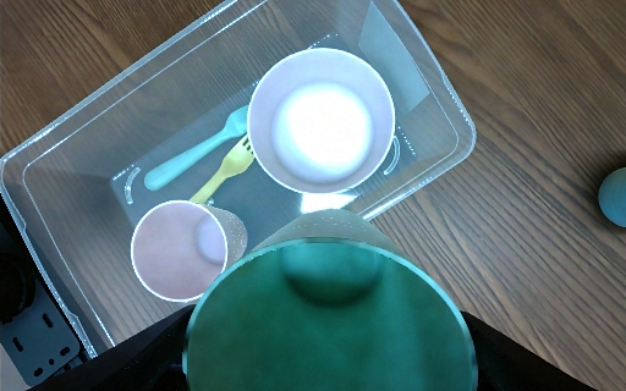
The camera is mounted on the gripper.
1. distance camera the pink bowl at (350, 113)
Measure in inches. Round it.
11 inches
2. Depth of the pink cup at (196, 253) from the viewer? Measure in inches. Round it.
12 inches
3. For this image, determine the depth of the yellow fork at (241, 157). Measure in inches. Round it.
12 inches
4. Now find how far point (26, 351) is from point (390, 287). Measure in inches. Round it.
15 inches
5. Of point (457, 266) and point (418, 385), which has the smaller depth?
point (418, 385)
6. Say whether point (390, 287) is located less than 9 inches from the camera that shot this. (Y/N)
Y
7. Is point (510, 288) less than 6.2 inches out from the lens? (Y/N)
N
